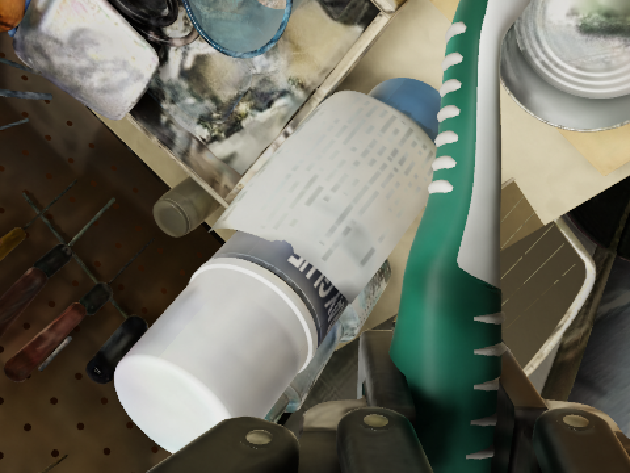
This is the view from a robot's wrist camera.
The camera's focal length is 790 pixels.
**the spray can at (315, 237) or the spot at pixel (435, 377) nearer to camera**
spot at pixel (435, 377)

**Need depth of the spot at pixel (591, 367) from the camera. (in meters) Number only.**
1.045

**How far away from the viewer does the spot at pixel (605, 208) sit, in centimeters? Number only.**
105.9

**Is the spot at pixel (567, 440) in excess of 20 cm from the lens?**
no

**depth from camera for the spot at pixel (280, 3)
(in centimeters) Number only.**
47.8

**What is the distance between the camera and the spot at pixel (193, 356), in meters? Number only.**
0.310

